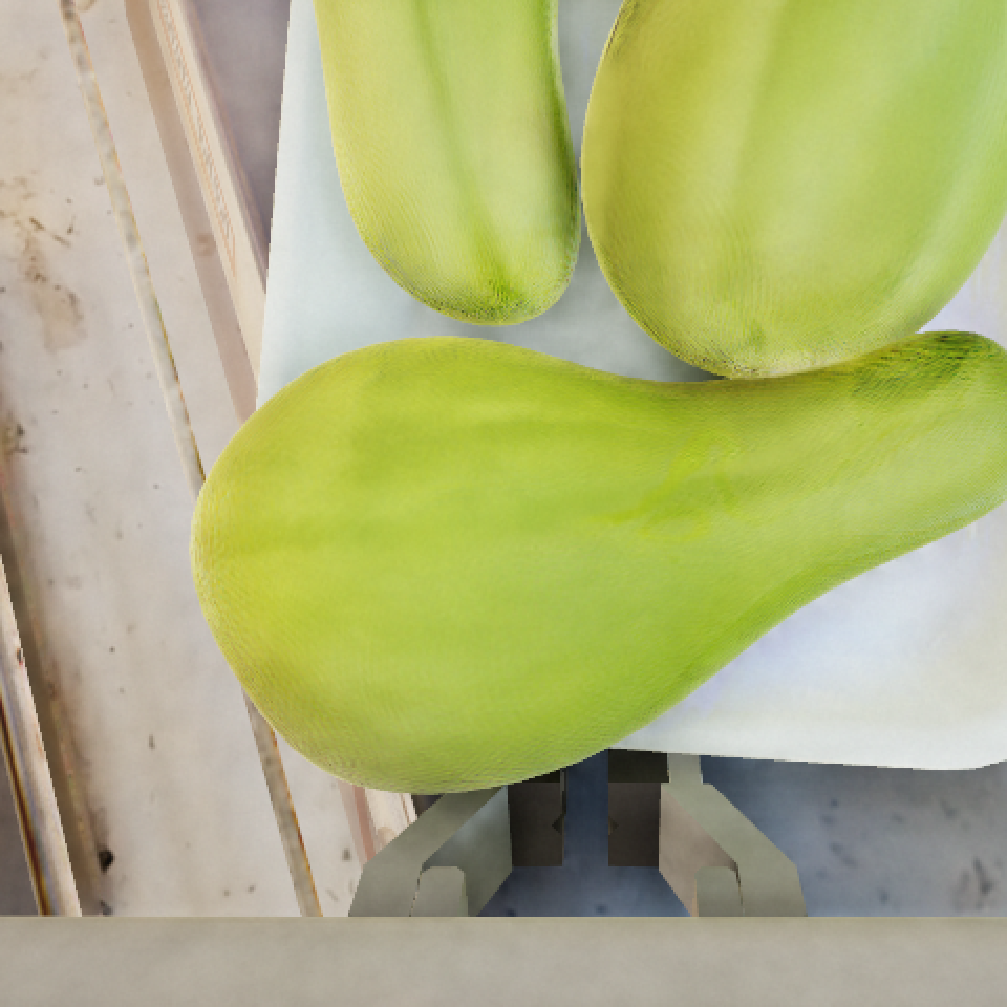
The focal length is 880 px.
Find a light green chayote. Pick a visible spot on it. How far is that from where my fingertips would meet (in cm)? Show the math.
Where the fingertips would meet: at (588, 744), depth ≈ 15.5 cm
Light green chayote: at (437, 143), depth ≈ 12.3 cm
Ahead = object depth − fingertip depth = 12.3 − 15.5 = -3.2 cm
Right of the fingertips ≈ -2.0 cm
Down from the fingertips ≈ -9.2 cm
Distance = √(ahead² + right² + down²) = √((-3.2)² + (-2.0)² + (-9.2)²) = 9.9 cm
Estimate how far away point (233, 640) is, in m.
0.116
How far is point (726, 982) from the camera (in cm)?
9.4
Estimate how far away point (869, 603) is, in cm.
15.1
